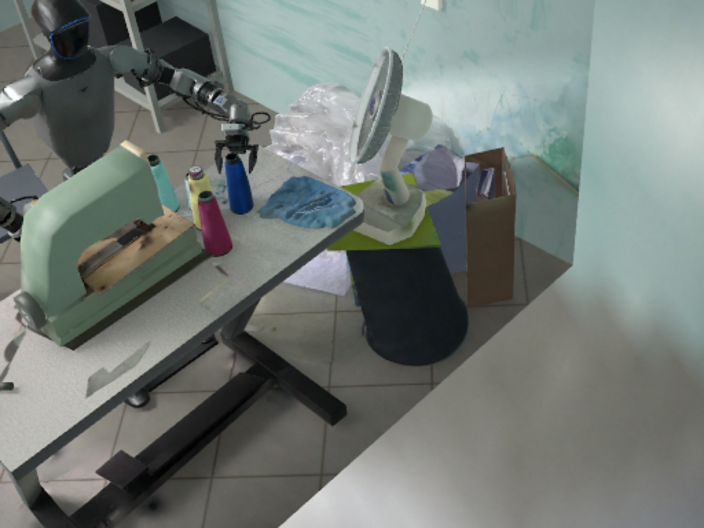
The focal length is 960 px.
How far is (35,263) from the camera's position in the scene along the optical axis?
7.019 feet

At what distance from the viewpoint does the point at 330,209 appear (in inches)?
97.30

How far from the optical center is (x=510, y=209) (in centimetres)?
289.7

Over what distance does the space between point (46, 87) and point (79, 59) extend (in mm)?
110

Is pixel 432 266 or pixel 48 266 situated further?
pixel 432 266

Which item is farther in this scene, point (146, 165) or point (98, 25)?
point (98, 25)

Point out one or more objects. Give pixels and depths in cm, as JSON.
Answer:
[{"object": "open cardboard box", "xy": [490, 223], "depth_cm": 292.1}, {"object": "desk fan", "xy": [377, 109], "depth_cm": 252.1}, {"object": "lime-green flat board", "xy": [424, 235], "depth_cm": 269.4}, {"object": "blue thread cone", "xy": [235, 179], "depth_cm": 245.1}, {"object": "tall dark rounded container", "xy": [407, 316], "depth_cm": 285.4}]

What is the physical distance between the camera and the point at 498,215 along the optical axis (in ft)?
9.53

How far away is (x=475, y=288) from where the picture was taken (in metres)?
3.10

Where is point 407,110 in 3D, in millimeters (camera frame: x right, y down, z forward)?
(146, -403, 2526)

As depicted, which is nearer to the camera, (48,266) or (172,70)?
(48,266)

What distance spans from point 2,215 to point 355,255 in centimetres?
97.4

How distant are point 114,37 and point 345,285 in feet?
5.45

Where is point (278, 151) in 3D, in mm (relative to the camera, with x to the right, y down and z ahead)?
(-264, -402, 3447)

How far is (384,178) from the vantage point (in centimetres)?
266.7

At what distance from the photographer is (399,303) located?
2.82 m

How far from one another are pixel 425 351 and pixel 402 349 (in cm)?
7.2

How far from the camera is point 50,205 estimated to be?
2.12m
